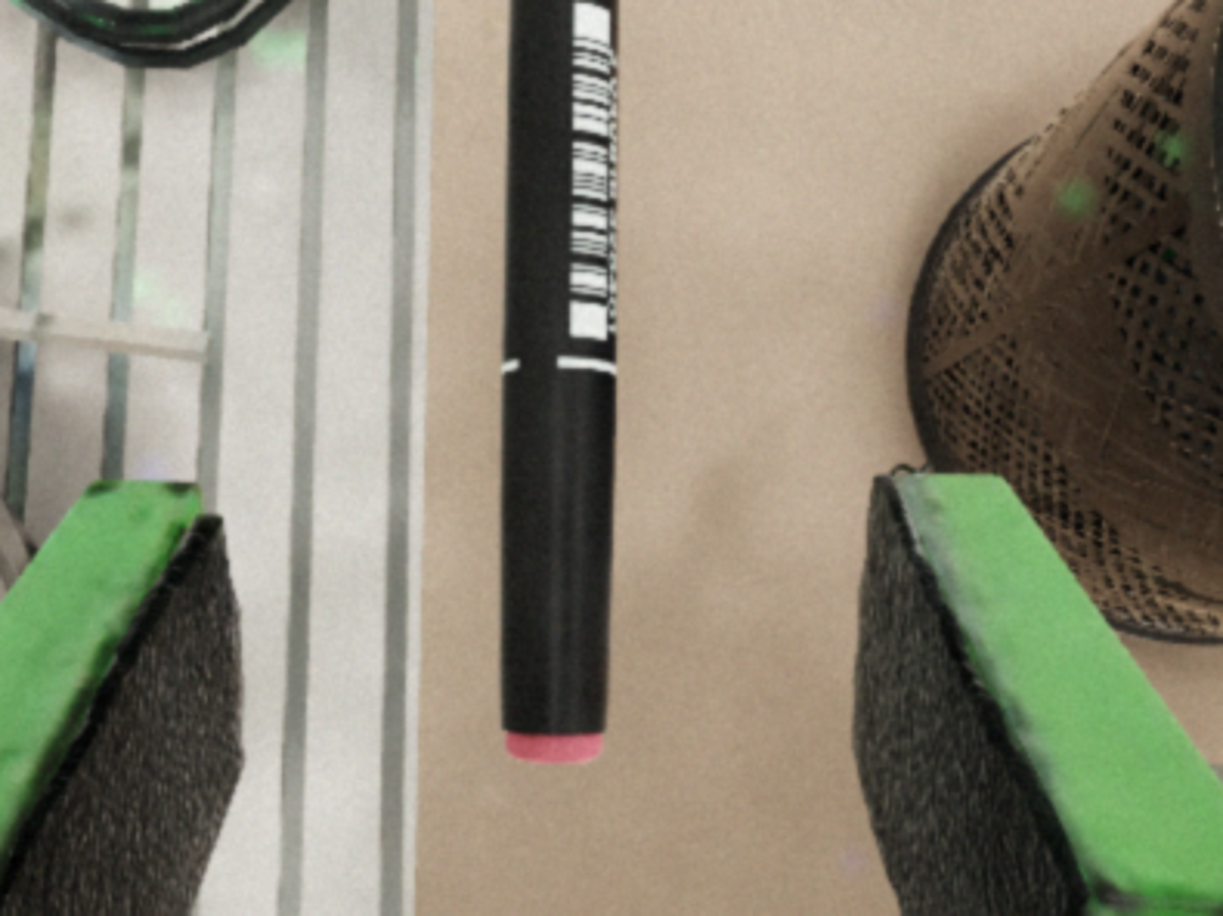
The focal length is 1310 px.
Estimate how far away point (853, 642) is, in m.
0.193
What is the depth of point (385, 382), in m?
0.345
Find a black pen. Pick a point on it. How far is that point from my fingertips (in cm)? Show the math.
Where the fingertips would meet: pixel (552, 610), depth ~ 8.9 cm
Black pen: pixel (537, 509), depth ~ 11.4 cm
Forward = object depth - fingertip depth = 11.4 - 8.9 = 2.5 cm
Right of the fingertips ~ -0.1 cm
Down from the fingertips ~ -0.4 cm
Distance = sqrt(forward**2 + right**2 + down**2) = sqrt(2.5**2 + (-0.1)**2 + (-0.4)**2) = 2.5 cm
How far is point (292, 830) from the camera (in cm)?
32.7
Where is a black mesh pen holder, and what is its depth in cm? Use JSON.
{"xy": [1218, 456], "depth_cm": 12.0}
